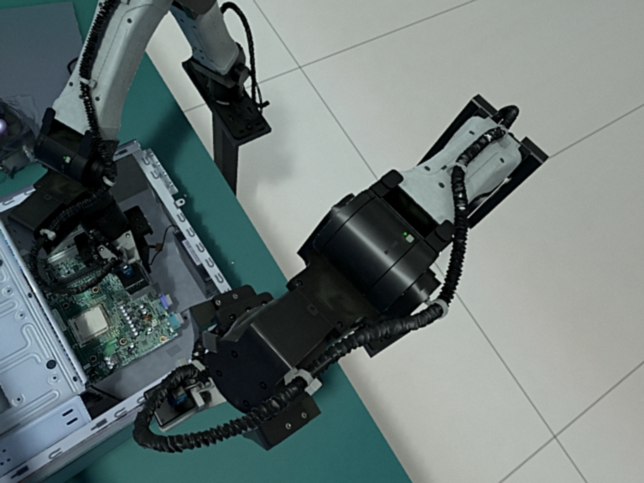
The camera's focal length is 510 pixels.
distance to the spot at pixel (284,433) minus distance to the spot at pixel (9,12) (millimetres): -540
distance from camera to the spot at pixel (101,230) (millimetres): 687
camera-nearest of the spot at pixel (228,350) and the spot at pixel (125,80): spot at pixel (228,350)
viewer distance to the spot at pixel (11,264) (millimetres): 671
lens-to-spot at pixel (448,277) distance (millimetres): 336
